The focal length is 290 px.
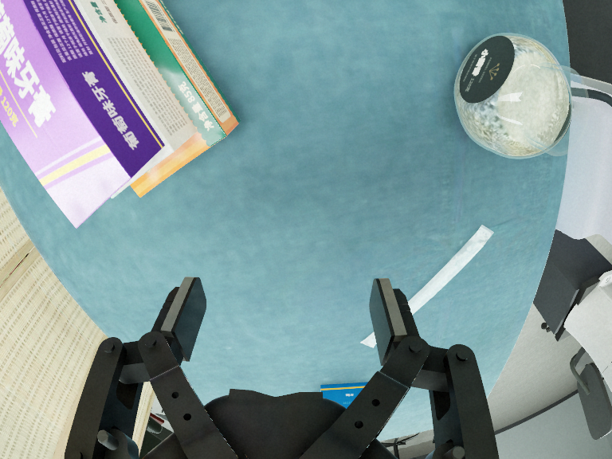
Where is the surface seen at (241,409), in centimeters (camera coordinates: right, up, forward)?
(-2.0, -5.7, 7.8)

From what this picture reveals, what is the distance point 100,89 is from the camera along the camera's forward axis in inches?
4.03

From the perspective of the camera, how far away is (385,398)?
0.076 m

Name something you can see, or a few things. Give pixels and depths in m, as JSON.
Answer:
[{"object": "long thin white packet", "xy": [469, 249], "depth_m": 0.287}, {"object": "orange cookie box", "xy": [154, 33], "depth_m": 0.139}]

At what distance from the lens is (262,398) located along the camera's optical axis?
0.273 feet

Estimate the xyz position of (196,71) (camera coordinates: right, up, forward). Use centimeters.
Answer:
(-7.7, 11.1, 17.4)

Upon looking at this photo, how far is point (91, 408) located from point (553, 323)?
72.1 centimetres

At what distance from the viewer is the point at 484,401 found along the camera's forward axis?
0.074m

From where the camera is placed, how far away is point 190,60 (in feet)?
0.562

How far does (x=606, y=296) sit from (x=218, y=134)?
2.129 feet

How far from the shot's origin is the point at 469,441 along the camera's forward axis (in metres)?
0.063

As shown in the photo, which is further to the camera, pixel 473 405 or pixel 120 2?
pixel 120 2

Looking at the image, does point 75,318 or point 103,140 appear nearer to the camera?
point 103,140

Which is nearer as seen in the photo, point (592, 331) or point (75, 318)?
point (592, 331)

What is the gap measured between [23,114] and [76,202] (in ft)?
0.181

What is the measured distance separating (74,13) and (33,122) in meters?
0.062

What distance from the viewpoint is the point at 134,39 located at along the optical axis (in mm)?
135

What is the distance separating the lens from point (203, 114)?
6.73 inches
